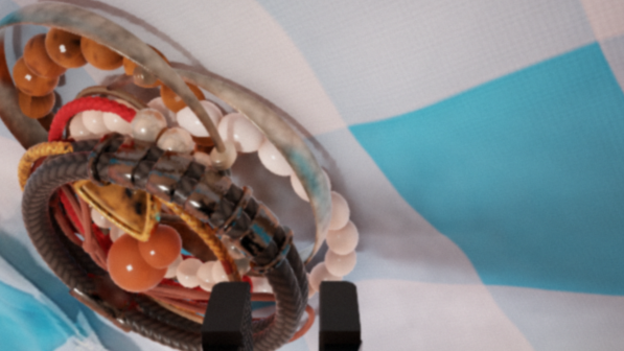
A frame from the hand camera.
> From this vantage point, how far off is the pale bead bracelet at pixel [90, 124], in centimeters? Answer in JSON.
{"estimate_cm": 14.3}
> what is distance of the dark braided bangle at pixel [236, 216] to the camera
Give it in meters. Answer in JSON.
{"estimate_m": 0.132}
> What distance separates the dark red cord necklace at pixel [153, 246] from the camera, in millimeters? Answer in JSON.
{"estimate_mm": 151}
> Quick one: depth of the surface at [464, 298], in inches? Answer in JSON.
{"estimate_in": 6.7}
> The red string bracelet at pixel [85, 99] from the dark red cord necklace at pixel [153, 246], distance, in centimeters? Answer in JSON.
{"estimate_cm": 3.7}
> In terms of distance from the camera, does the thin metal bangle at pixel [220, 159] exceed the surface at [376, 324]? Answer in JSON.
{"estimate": false}
